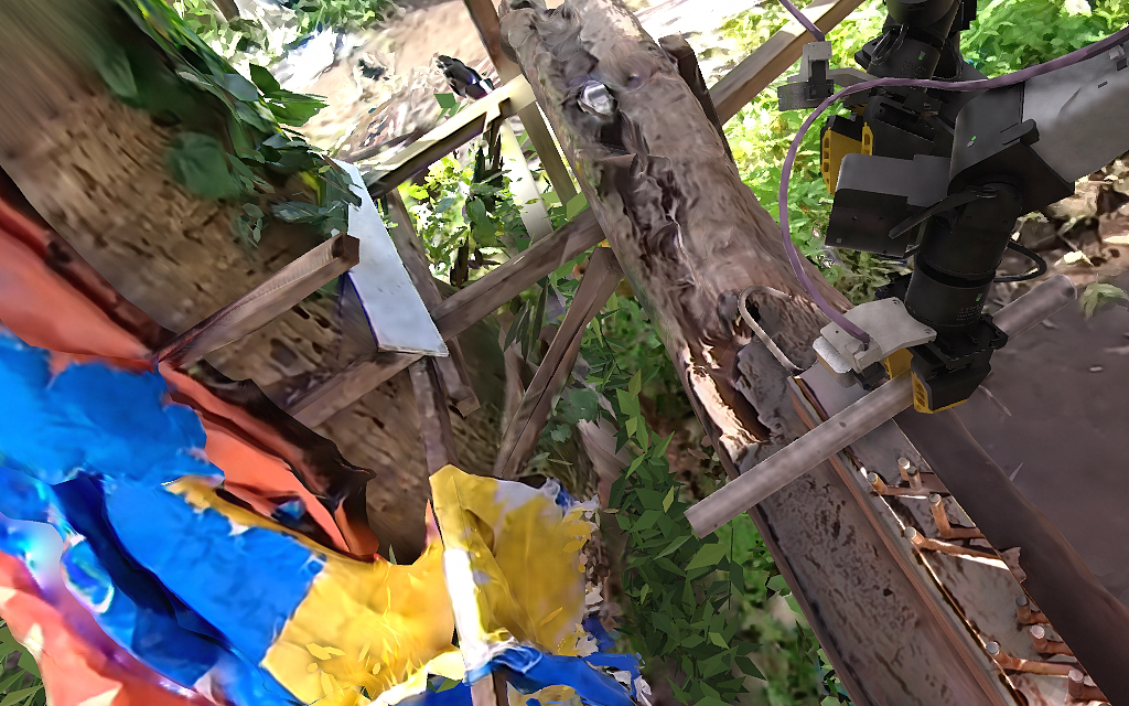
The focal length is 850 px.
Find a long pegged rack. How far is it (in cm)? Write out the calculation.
Location: (884, 491)
Edge pixels: (930, 611), (1001, 558)
Apparent size = √((1001 − 930)² + (611 − 558)²) = 89 px
Actual size ≈ 7.1 cm
Depth = focal length × actual size ÷ apparent size = 850 × 7.1 ÷ 89 = 67.8 cm
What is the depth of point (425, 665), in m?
1.162
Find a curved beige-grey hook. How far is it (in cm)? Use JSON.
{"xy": [767, 289], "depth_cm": 93.9}
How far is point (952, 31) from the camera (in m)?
0.950
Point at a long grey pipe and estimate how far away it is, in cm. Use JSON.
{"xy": [756, 481], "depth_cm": 72.7}
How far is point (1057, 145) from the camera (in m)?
0.511
